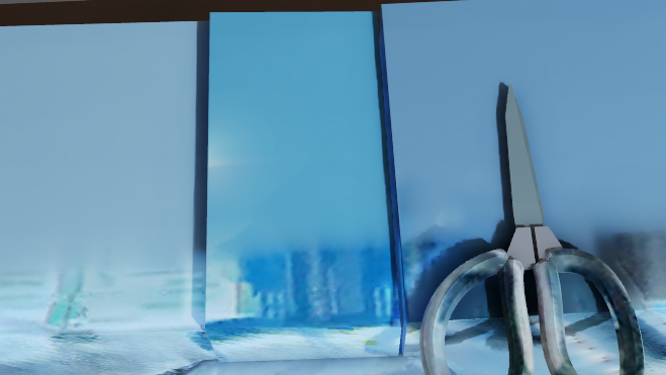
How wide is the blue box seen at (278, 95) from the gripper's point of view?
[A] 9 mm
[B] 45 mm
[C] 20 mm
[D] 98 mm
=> D
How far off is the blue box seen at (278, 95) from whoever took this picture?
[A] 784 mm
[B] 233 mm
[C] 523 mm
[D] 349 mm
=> C
